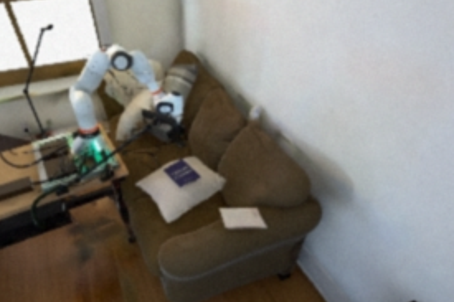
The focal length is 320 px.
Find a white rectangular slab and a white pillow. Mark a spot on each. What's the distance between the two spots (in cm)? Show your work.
White rectangular slab: at (230, 221), depth ≈ 156.4 cm
White pillow: at (210, 182), depth ≈ 198.4 cm
Difference in the image plane ≈ 21.4 cm
Depth difference = 198.4 − 156.4 = 42.0 cm
Straight-line distance = √(difference in the image plane² + depth difference²) = √(21.4² + 42.0²) = 47.1 cm
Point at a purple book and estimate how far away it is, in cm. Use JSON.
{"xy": [179, 175], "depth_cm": 200.5}
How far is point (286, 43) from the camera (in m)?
1.715
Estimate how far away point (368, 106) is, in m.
1.345
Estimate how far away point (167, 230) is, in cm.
187.2
